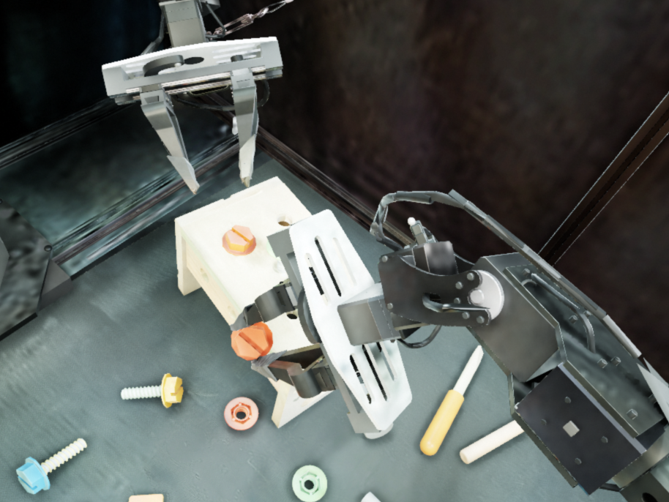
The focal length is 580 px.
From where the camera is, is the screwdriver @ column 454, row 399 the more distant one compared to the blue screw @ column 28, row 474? yes
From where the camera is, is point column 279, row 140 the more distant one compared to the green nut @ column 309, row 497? yes
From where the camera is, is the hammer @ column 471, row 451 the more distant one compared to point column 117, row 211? no
